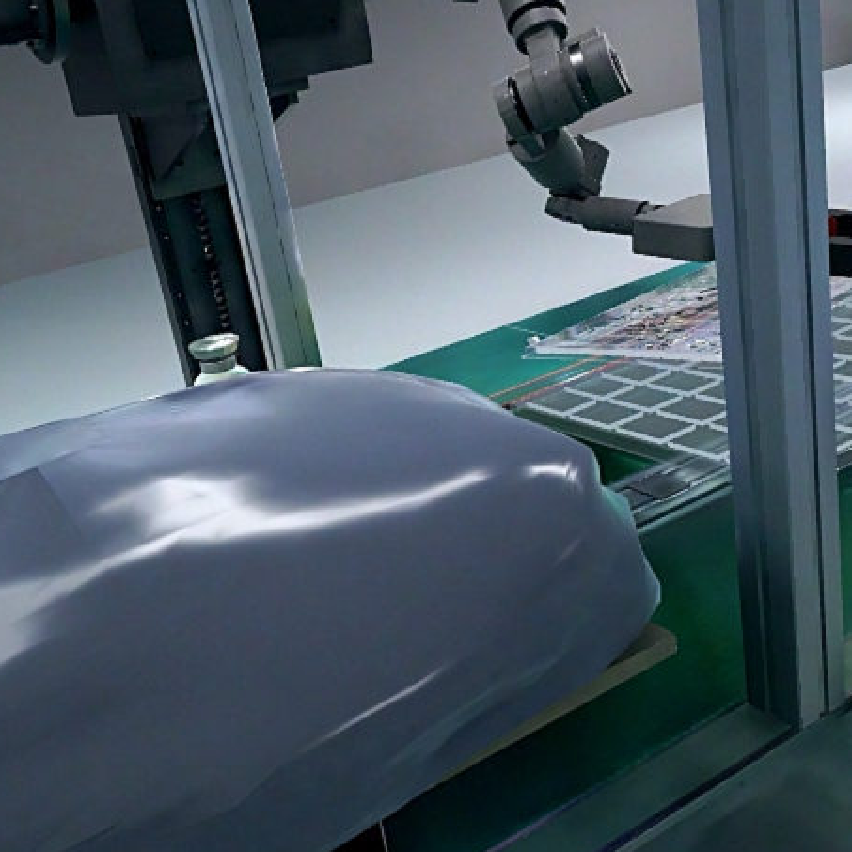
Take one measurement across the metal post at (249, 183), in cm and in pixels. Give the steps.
Physical size ≈ 5.2 cm
Endpoints: (228, 188), (283, 175)
Size in pixels = √((283 - 228)² + (188 - 175)²) = 57 px
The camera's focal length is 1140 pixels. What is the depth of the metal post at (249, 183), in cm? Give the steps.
Distance = focal length · physical size / size in pixels = 1140 · 5.2 / 57 = 104.0 cm
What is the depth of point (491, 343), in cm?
146.5
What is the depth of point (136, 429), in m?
0.561
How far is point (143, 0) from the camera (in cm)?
120.0
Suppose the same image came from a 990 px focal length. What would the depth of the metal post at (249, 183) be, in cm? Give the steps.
Distance = focal length · physical size / size in pixels = 990 · 5.2 / 57 = 90.3 cm
